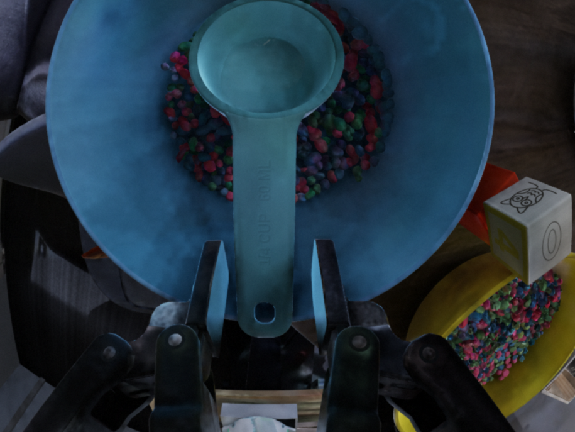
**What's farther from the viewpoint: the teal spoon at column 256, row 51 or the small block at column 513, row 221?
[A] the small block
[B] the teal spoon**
[B]

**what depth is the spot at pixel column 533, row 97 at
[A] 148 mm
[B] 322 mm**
[A]

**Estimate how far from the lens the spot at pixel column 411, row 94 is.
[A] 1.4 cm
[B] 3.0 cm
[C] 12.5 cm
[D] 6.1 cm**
[C]

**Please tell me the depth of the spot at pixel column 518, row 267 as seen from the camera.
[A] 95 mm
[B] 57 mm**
[A]

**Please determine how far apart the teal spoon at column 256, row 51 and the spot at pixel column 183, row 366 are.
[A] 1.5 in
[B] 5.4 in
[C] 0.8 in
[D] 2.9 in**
[B]

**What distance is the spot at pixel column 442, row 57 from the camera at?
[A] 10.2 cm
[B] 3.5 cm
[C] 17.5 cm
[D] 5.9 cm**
[A]

